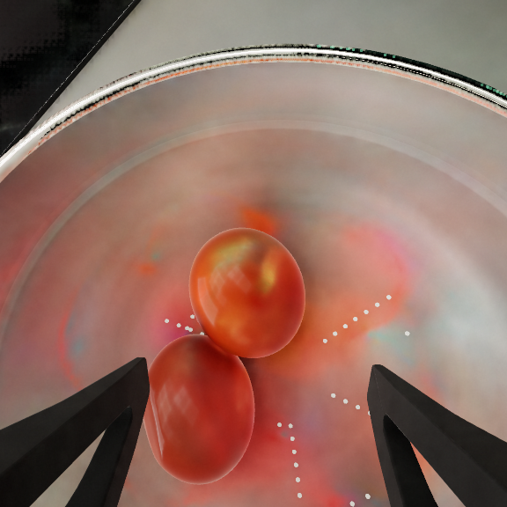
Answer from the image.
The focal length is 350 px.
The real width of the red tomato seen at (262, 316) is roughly 52 mm.
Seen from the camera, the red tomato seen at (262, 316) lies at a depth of 145 mm.
